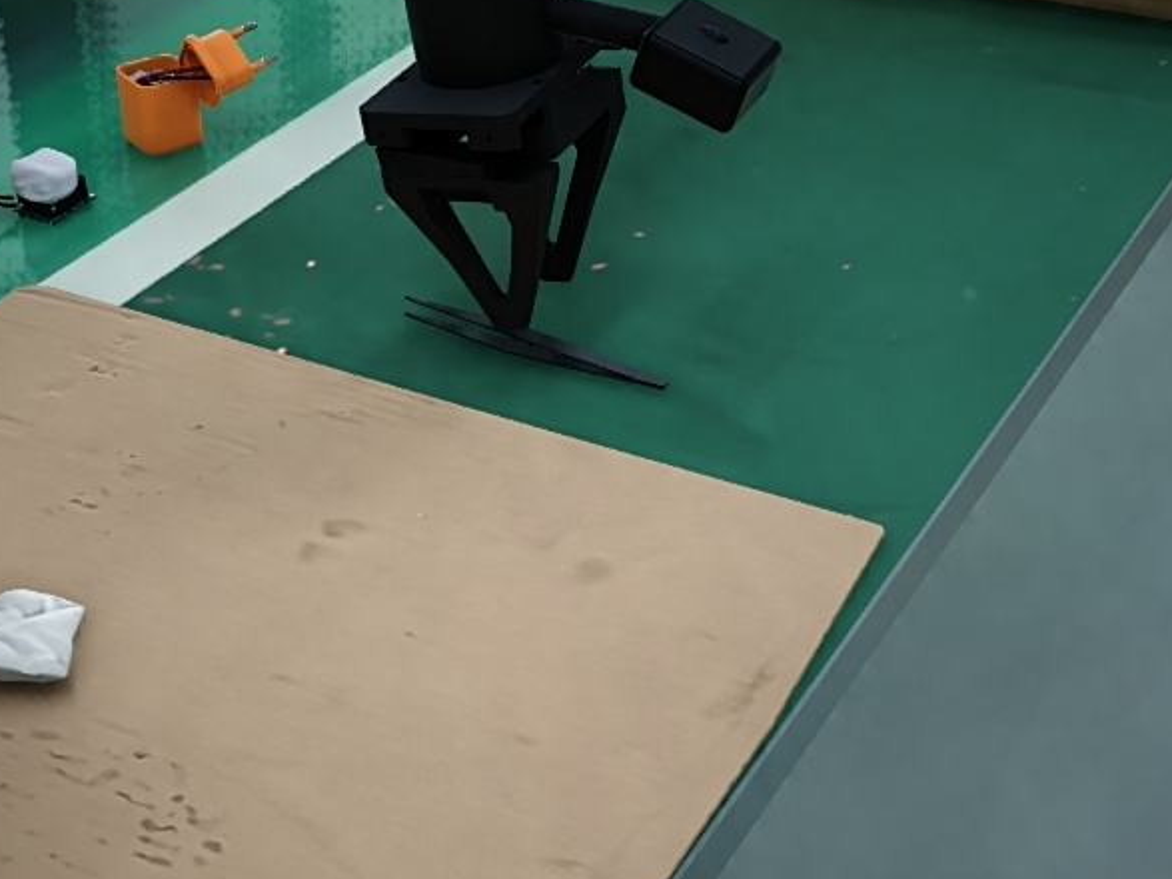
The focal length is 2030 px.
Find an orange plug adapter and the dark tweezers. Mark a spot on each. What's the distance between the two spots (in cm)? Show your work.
Orange plug adapter: at (168, 88), depth ≈ 95.8 cm
Dark tweezers: at (607, 366), depth ≈ 81.6 cm
Offset in the image plane ≈ 25.6 cm
Depth offset = 95.8 - 81.6 = 14.2 cm
Distance = √(offset in the image plane² + depth offset²) = √(25.6² + 14.2²) = 29.3 cm
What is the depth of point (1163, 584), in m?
2.018
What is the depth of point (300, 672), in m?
0.665
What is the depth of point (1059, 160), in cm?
98.2
